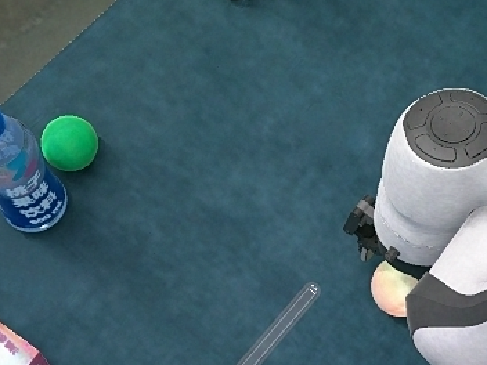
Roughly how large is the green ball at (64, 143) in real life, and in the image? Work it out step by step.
Actual size ~ 6.0 cm
Edge pixels: (41, 143), (97, 143)
Apparent size = 97 - 41 = 56 px
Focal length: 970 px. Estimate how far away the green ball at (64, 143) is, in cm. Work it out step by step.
Distance from the camera = focal length * actual size / apparent size = 970 * 6.0 / 56 = 103.9 cm
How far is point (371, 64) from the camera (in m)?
1.17
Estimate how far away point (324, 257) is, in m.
1.07
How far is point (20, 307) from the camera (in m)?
1.04
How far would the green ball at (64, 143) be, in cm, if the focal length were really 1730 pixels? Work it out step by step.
Distance from the camera = focal length * actual size / apparent size = 1730 * 6.0 / 56 = 185.4 cm
